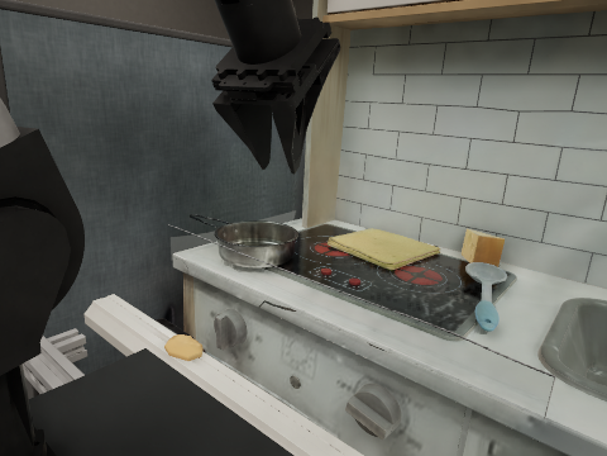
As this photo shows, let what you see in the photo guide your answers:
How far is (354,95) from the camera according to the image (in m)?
0.62

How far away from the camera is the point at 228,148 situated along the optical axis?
63.8 centimetres

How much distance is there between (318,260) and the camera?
0.50 metres

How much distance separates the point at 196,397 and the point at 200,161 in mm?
409

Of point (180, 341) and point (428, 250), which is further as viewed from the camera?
point (428, 250)

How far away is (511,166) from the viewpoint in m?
0.51

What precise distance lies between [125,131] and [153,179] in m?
0.07

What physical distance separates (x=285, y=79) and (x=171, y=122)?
0.923 feet

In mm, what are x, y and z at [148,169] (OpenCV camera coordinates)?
(-202, -77, 540)

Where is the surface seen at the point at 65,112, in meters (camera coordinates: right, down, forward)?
(-0.258, -0.125, 0.447)

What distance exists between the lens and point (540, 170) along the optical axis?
1.605 ft

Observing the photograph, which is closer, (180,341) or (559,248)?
(180,341)

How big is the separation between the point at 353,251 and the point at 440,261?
106mm

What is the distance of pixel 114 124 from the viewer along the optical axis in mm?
492

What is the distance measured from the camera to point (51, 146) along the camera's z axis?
17.46 inches

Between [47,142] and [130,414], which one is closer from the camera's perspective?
[130,414]

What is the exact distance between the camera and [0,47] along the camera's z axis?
39.3 centimetres
